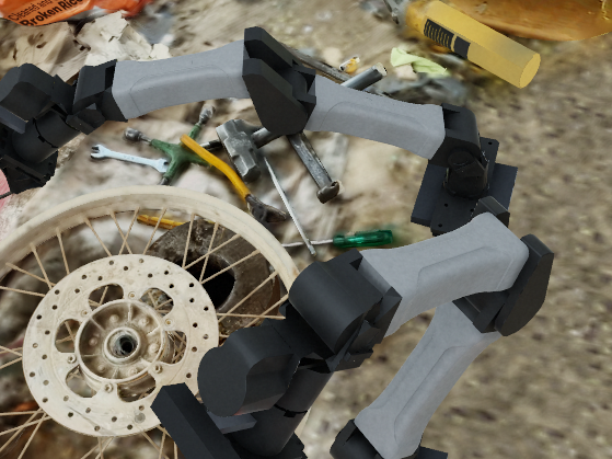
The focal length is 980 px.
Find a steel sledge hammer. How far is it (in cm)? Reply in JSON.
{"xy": [242, 158], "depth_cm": 152.5}
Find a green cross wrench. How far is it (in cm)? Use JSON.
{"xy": [136, 136], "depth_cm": 157.4}
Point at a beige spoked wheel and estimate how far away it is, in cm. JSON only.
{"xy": [118, 374], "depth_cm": 123.1}
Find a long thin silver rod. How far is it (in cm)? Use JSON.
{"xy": [291, 213], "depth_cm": 149.7}
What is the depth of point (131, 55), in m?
1.688
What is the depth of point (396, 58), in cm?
168.6
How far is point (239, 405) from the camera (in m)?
0.776
